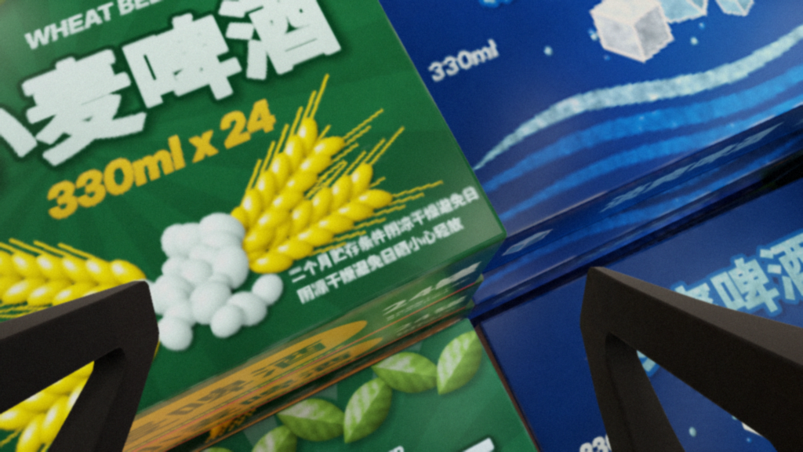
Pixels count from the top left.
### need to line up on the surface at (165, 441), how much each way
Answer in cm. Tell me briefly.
Slide 15.8 centimetres left and 25.4 centimetres down.

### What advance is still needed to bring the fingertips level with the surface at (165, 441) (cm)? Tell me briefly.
Estimated 20.1 centimetres.

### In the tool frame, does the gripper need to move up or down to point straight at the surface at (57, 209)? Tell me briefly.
Shift down.

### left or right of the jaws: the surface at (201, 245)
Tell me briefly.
Hmm, left.

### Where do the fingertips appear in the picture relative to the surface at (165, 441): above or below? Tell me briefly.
The fingertips appear above the surface at (165, 441) in the picture.

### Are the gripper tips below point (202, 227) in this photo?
Yes.

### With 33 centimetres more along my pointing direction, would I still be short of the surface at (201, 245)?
No.

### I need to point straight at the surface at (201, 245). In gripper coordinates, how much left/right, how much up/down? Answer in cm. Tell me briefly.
The gripper should go 8.8 centimetres left and 6.7 centimetres down.

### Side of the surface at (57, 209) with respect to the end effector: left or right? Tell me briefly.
Easy: left.

